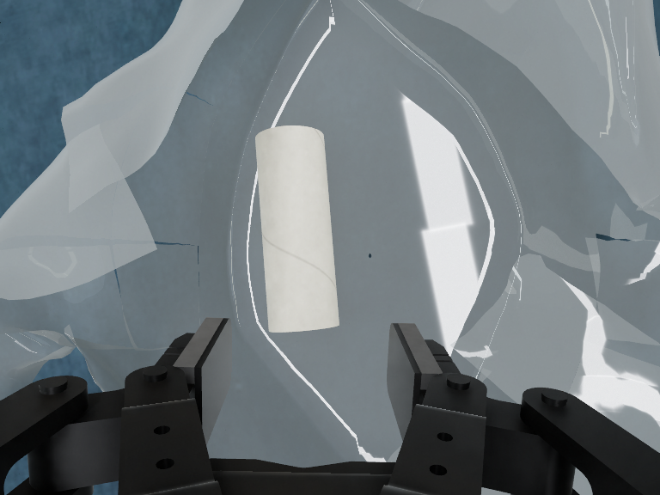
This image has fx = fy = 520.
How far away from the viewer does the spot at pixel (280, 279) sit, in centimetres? 27.0
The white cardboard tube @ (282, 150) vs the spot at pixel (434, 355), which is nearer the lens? spot at pixel (434, 355)
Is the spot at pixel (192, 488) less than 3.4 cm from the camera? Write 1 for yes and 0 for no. 0
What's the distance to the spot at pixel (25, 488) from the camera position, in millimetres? 102
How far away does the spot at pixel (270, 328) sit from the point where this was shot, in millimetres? 277
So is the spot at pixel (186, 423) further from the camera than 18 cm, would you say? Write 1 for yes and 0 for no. 0
